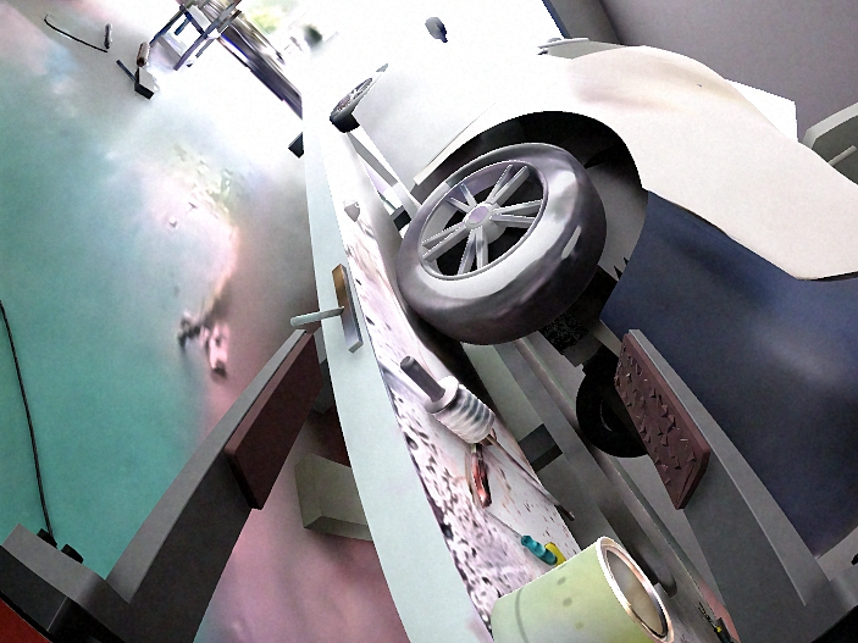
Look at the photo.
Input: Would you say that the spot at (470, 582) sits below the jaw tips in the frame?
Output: Yes.
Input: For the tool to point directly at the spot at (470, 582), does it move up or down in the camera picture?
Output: Down.
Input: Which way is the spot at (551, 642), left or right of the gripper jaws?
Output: Right.
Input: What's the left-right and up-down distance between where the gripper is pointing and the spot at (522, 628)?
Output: Right 58 millimetres, down 390 millimetres.
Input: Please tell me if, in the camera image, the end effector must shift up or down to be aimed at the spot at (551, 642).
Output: Down.
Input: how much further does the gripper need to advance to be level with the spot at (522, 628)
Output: 69 millimetres.
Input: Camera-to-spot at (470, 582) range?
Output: 403 millimetres.
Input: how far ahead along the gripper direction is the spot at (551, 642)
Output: 46 millimetres.
